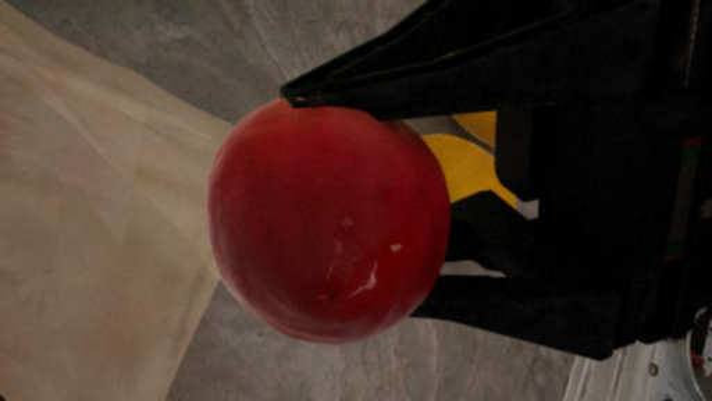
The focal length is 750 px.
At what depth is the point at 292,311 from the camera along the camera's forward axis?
0.14m

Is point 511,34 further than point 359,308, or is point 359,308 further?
point 511,34

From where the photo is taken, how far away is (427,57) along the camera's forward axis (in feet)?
0.64

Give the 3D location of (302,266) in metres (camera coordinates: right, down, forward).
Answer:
(-0.010, 0.012, 0.134)

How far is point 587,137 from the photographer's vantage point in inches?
7.89

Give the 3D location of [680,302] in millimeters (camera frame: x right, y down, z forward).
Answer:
(87, 27, 201)

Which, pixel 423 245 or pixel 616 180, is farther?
pixel 616 180

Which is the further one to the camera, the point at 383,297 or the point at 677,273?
the point at 677,273

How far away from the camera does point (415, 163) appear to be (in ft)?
0.54

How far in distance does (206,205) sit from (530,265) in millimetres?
90

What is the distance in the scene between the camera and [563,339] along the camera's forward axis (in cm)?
19.5

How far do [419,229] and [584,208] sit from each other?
3.05 inches

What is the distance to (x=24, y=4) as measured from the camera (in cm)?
34.8

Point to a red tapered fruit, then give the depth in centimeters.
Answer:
[327,210], 13.9 centimeters

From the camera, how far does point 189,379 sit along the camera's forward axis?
0.35 meters

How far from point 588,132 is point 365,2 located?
300mm

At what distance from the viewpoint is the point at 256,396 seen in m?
0.37
